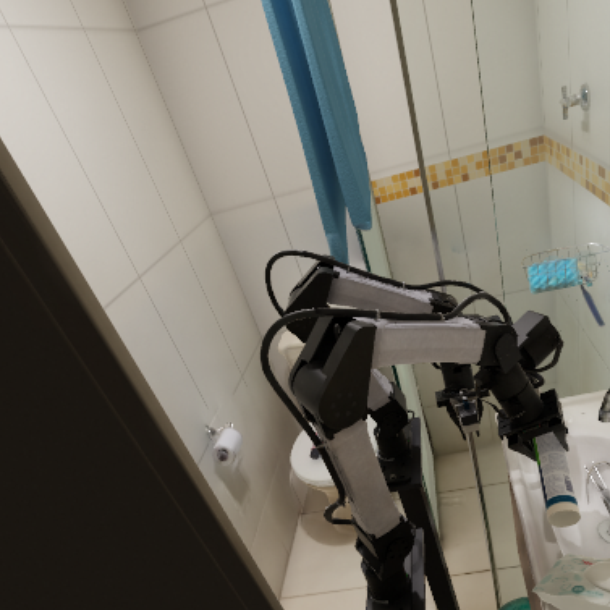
Q1. Tell me the distance between the camera and pixel (408, 343).
A1. Approximately 63.6 cm

Q2. Which one's further back, pixel (393, 322) or pixel (416, 309)?
A2. Pixel (416, 309)

Q3. I want to know how far pixel (348, 470) is from the camera.
A3. Approximately 64.1 cm

